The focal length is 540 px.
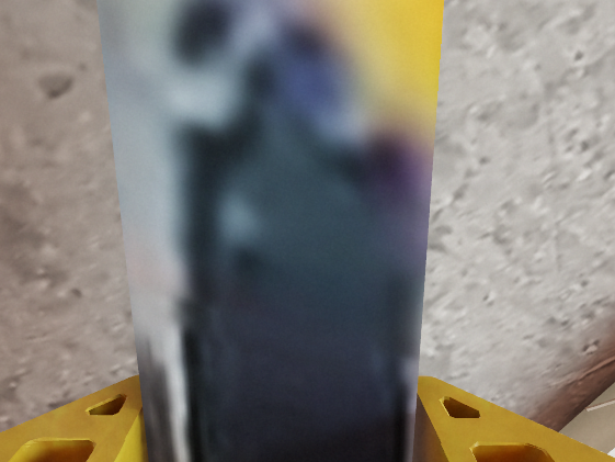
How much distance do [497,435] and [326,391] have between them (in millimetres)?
27

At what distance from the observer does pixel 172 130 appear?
0.077 metres

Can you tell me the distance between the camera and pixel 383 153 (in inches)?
3.12

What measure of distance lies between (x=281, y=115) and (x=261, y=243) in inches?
0.74

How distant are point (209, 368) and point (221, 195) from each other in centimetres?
2.8

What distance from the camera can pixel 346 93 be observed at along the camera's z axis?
7.7cm

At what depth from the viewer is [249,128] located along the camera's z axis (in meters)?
0.077

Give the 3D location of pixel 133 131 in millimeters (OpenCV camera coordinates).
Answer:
(-25, -14, 76)

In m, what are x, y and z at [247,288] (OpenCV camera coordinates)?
(-0.010, 0.009, 0.082)

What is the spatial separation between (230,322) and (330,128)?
33 millimetres

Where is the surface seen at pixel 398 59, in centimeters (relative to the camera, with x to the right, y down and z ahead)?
(1.2, -2.4, 7.7)

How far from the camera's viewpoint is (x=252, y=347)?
0.084 meters

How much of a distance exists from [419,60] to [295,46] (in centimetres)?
1.7

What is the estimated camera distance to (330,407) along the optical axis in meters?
0.088

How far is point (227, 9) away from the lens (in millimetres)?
74

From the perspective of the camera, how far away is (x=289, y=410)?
0.087 m

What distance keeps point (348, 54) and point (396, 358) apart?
0.154 ft

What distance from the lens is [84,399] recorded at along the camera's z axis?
8.9 cm
